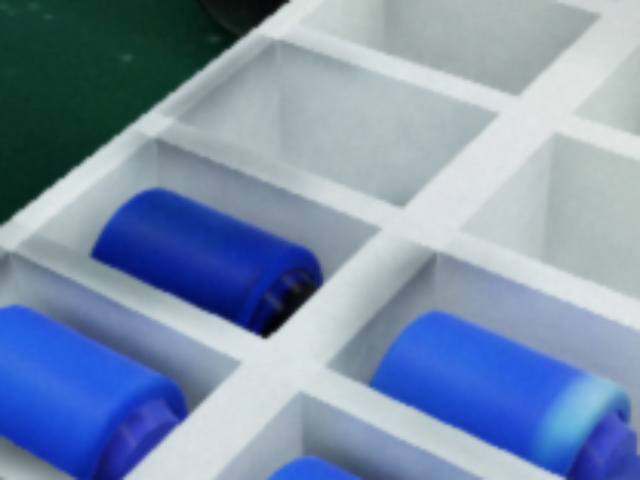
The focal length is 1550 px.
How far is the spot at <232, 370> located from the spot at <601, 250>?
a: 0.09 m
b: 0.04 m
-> a
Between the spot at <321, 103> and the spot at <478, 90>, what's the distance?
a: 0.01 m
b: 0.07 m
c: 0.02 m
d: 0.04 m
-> d
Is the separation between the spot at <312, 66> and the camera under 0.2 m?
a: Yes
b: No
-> b
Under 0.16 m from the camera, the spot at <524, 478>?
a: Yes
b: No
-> b
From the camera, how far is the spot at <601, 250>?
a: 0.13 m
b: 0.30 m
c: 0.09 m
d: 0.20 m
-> b
